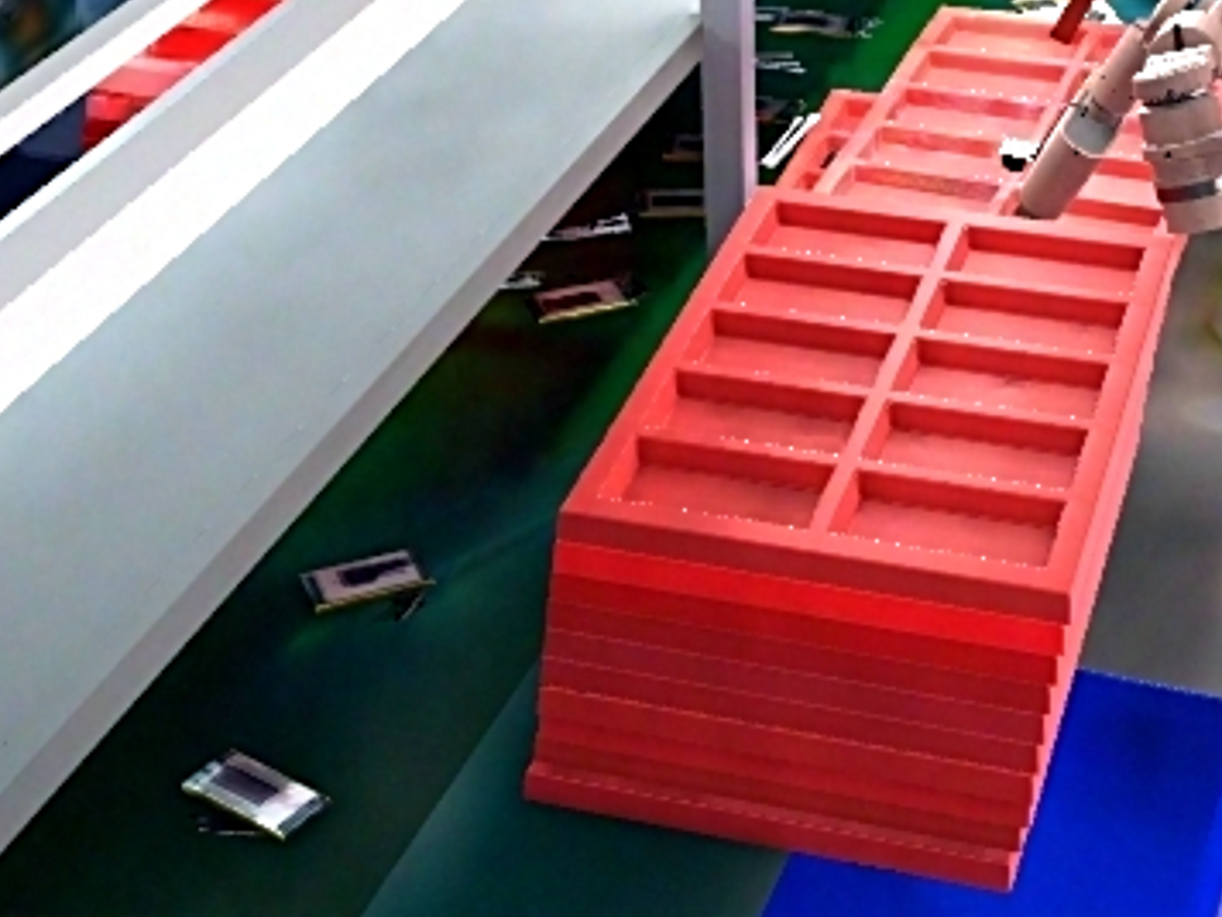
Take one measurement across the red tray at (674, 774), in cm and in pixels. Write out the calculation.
True size ~ 39.8 cm
Edges: (535, 748), (1023, 841)
Size in pixels = sqrt((1023 - 535)**2 + (841 - 748)**2) = 497 px
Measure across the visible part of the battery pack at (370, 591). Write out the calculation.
True size ~ 11.1 cm
Edges: (312, 605), (432, 577)
Size in pixels = sqrt((432 - 312)**2 + (605 - 577)**2) = 123 px
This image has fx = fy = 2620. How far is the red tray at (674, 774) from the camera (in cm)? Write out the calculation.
Distance = focal length * true size / size in pixels = 2620 * 39.8 / 497 = 209.8 cm
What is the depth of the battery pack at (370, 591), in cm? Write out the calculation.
Distance = focal length * true size / size in pixels = 2620 * 11.1 / 123 = 236.4 cm
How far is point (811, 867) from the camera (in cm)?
243.8
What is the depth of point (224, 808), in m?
2.114
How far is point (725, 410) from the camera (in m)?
2.191
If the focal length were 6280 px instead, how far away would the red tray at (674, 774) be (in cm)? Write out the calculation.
Distance = focal length * true size / size in pixels = 6280 * 39.8 / 497 = 502.9 cm
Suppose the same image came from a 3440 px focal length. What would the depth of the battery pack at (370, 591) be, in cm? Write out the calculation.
Distance = focal length * true size / size in pixels = 3440 * 11.1 / 123 = 310.4 cm
